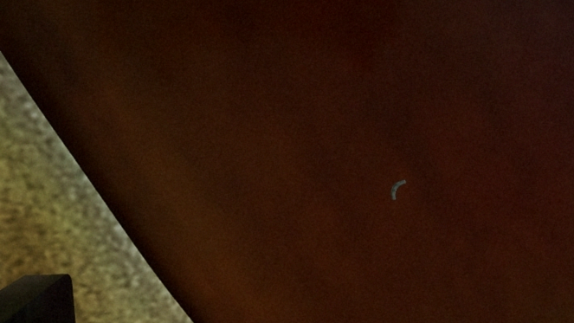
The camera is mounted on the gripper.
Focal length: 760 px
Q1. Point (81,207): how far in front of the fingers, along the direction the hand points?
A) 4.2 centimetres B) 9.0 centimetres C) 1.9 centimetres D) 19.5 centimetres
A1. B)

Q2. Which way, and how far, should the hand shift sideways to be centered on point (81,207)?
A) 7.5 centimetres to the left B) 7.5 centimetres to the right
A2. A)

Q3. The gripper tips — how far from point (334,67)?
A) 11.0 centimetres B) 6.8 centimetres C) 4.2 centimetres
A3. A)

